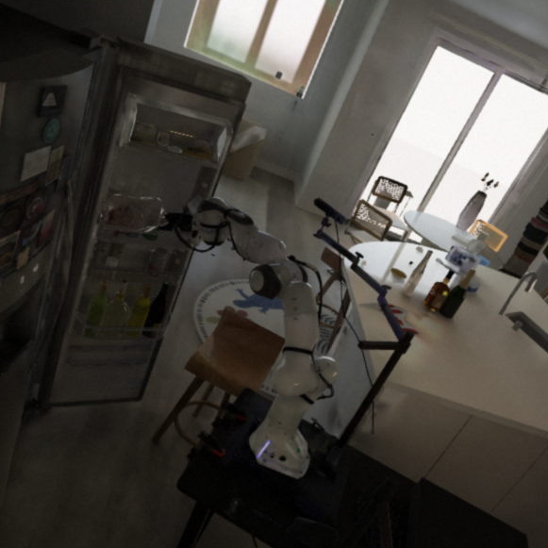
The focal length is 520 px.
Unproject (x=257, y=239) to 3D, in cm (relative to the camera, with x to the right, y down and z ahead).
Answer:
(-5.4, -11.6, 175.2)

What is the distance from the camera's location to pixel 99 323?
6.997 feet

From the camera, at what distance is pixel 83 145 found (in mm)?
1874

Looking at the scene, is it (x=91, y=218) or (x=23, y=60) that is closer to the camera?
(x=23, y=60)

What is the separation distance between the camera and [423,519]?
1.744m

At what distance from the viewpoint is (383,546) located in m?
1.274

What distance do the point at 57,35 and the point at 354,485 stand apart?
5.885ft

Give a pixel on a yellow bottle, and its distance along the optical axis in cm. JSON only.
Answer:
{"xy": [138, 318], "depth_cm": 220.5}

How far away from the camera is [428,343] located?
266.0 centimetres

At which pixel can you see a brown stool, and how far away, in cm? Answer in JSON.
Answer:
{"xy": [235, 353], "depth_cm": 253.6}

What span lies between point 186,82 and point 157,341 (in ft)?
3.973

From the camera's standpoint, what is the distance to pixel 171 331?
347.1 centimetres

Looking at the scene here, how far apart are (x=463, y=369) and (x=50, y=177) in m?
2.095

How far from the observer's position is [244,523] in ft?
5.141

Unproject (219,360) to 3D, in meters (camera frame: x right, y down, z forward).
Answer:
(-0.255, 0.406, 2.438)

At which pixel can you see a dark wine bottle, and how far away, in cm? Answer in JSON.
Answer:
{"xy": [158, 309], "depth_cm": 223.0}

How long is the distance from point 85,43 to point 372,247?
2.418m

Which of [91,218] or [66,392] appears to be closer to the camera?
[91,218]

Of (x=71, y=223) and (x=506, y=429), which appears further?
(x=506, y=429)

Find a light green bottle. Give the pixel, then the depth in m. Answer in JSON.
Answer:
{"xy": [100, 304], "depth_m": 2.081}

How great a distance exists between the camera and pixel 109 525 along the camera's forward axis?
2185 millimetres
